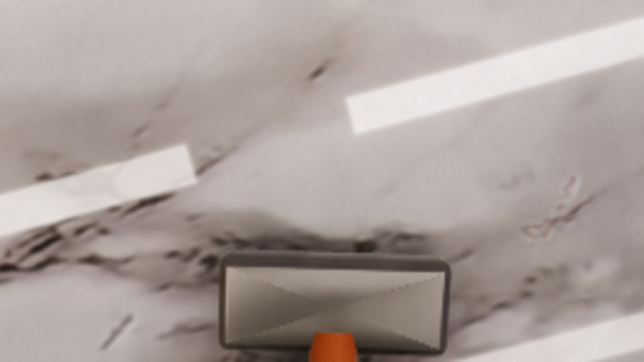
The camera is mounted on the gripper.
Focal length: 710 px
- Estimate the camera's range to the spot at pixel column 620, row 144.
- 13 cm
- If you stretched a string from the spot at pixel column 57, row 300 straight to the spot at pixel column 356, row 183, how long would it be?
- 6 cm
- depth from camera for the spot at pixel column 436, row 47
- 13 cm
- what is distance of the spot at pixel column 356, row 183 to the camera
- 13 cm
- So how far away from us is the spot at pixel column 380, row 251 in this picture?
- 13 cm
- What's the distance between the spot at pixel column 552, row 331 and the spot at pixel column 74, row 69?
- 10 cm
